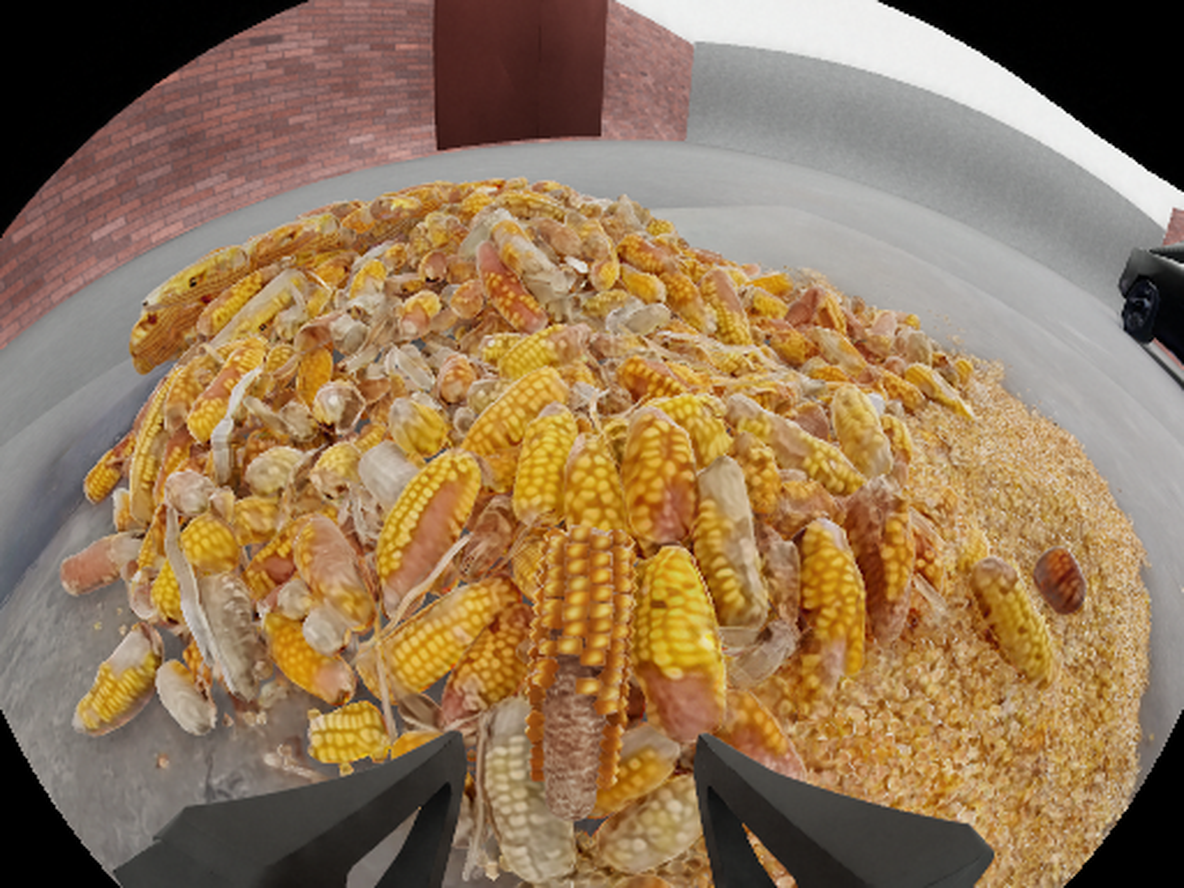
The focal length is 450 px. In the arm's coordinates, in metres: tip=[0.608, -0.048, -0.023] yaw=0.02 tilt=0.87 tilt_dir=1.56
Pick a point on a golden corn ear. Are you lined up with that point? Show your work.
Golden corn ear: at (826, 590)
Going straight down, the gripper lands at: (578, 774)
Error right in the picture ≈ 0.112 m
Error up in the picture ≈ 0.070 m
Picture right, in the arm's axes = (cos(yaw), sin(yaw)) = (cos(0.02), sin(0.02)) = (1.000, 0.020)
Picture up, in the arm's axes = (-sin(yaw), cos(yaw)) = (-0.020, 1.000)
Move = error right · picture right + error up · picture up = 0.112 · (1.000, 0.020) + 0.070 · (-0.020, 1.000) = (0.111, 0.072) m
New position = tip + move = (0.608, -0.048) + (0.111, 0.072) = (0.719, 0.024) m
Length of the move = √(0.111² + 0.072²) = 0.132 m
Lined up (within 0.02 m)? 0.132 ≥ 0.02, so no
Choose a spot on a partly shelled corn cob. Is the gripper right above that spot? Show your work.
Partly shelled corn cob: at (565, 757)
Going straight down, the gripper lands at: (578, 774)
Error right in the picture ≈ -0.004 m
Error up in the picture ≈ 0.006 m
Picture right, in the arm's axes = (cos(yaw), sin(yaw)) = (cos(0.02), sin(0.02)) = (1.000, 0.020)
Picture up, in the arm's axes = (-sin(yaw), cos(yaw)) = (-0.020, 1.000)
Move = error right · picture right + error up · picture up = -0.004 · (1.000, 0.020) + 0.006 · (-0.020, 1.000) = (-0.004, 0.006) m
New position = tip + move = (0.608, -0.048) + (-0.004, 0.006) = (0.604, -0.042) m
Length of the move = √((-0.004)² + 0.006²) = 0.007 m
Lined up (within 0.02 m)? 0.007 < 0.02, so yes
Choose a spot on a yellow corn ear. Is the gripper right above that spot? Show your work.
Yellow corn ear: at (664, 583)
Going straight down, the gripper lands at: (578, 774)
Error right in the picture ≈ 0.031 m
Error up in the picture ≈ 0.067 m
Picture right, in the arm's axes = (cos(yaw), sin(yaw)) = (cos(0.02), sin(0.02)) = (1.000, 0.020)
Picture up, in the arm's axes = (-sin(yaw), cos(yaw)) = (-0.020, 1.000)
Move = error right · picture right + error up · picture up = 0.031 · (1.000, 0.020) + 0.067 · (-0.020, 1.000) = (0.030, 0.068) m
New position = tip + move = (0.608, -0.048) + (0.030, 0.068) = (0.638, 0.020) m
Length of the move = √(0.030² + 0.068²) = 0.074 m
Lined up (within 0.02 m)? 0.074 ≥ 0.02, so no
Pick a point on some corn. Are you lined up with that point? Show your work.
Corn: at (209, 396)
Going straight down, the gripper lands at: (578, 774)
Error right in the picture ≈ -0.267 m
Error up in the picture ≈ 0.179 m
Picture right, in the arm's axes = (cos(yaw), sin(yaw)) = (cos(0.02), sin(0.02)) = (1.000, 0.020)
Picture up, in the arm's axes = (-sin(yaw), cos(yaw)) = (-0.020, 1.000)
Move = error right · picture right + error up · picture up = -0.267 · (1.000, 0.020) + 0.179 · (-0.020, 1.000) = (-0.271, 0.174) m
New position = tip + move = (0.608, -0.048) + (-0.271, 0.174) = (0.337, 0.126) m
Length of the move = √((-0.271)² + 0.174²) = 0.322 m
Lined up (within 0.02 m)? 0.322 ≥ 0.02, so no
